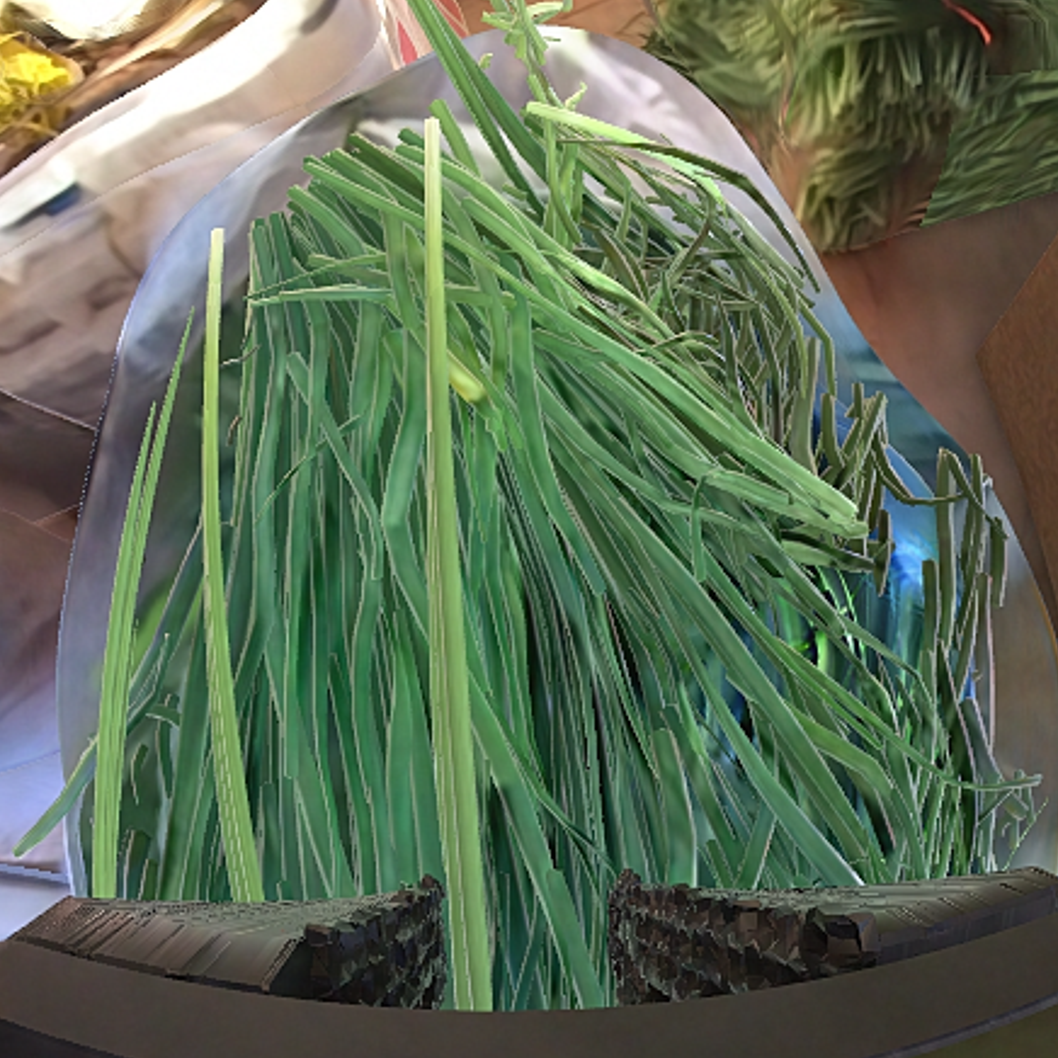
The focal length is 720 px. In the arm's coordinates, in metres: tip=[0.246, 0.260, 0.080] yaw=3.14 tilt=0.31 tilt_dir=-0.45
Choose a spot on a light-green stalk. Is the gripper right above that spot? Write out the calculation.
Light-green stalk: pixel (105, 782)
Going straight down, the gripper lands at: (606, 818)
Offset right in the image ≈ -0.149 m
Offset up in the image ≈ 0.003 m
Image right, in the arm's axes = (cos(yaw), sin(yaw)) = (cos(3.14), sin(3.14)) = (-1.000, 0.002)
Image up, in the arm's axes = (-sin(yaw), cos(yaw)) = (-0.002, -1.000)
Move = offset right × image right + offset up × image up = -0.149 × (-1.000, 0.002) + 0.003 × (-0.002, -1.000) = (0.149, -0.003) m
Goal = tip + move = (0.246, 0.260) + (0.149, -0.003) = (0.395, 0.257) m
Distance to move = √(0.149² + (-0.003)²) = 0.149 m
Lined up (within 0.02 m)? 0.149 ≥ 0.02, so no
